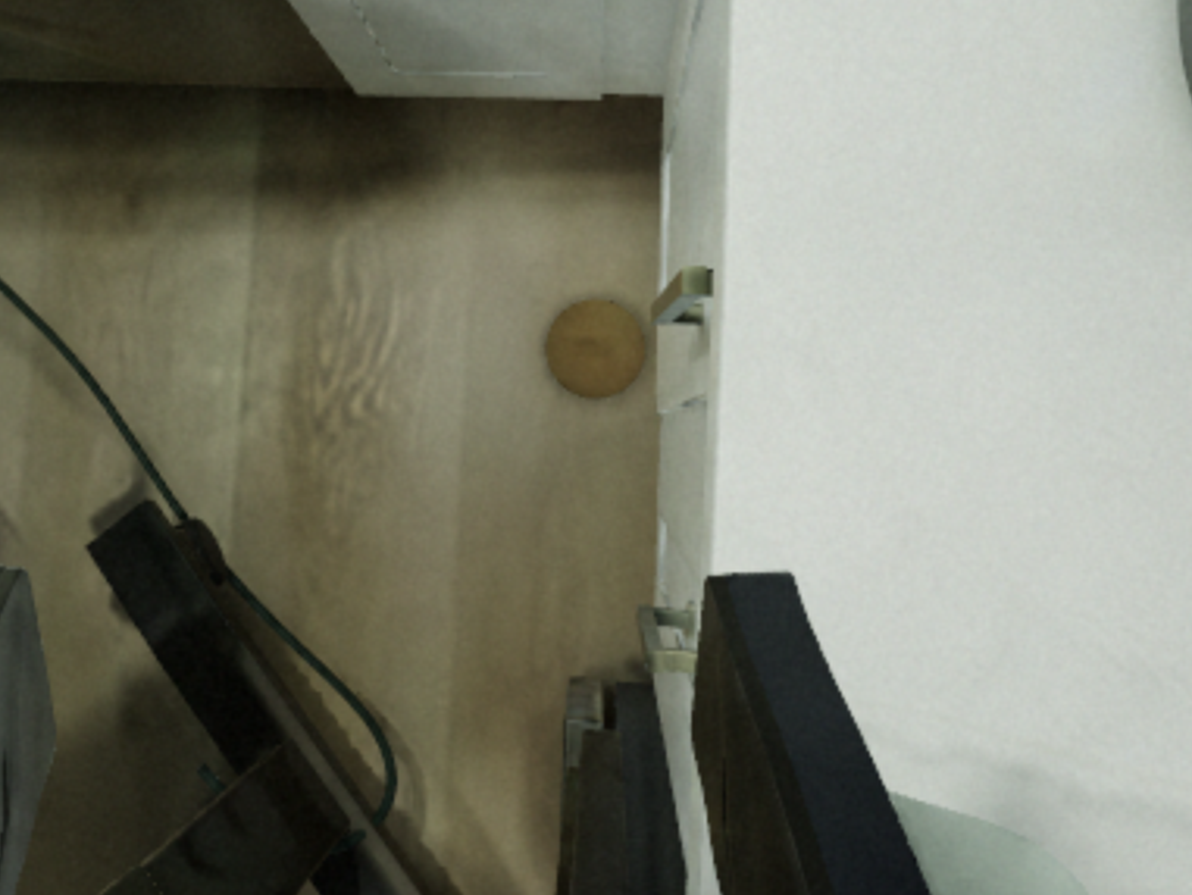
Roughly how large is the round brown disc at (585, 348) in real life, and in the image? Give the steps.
Actual size ≈ 9.7 cm
Opposite edges: (544, 348), (643, 348)
Apparent size = 643 − 544 = 99 px
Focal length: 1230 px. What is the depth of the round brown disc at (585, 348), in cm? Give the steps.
Distance from the camera = focal length × actual size ÷ apparent size = 1230 × 9.7 ÷ 99 = 120.5 cm
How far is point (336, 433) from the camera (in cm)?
124.6
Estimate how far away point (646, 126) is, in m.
1.239
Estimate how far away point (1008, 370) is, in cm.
30.1
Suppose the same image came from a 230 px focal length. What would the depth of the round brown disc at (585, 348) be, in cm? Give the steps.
Distance from the camera = focal length × actual size ÷ apparent size = 230 × 9.7 ÷ 99 = 22.5 cm
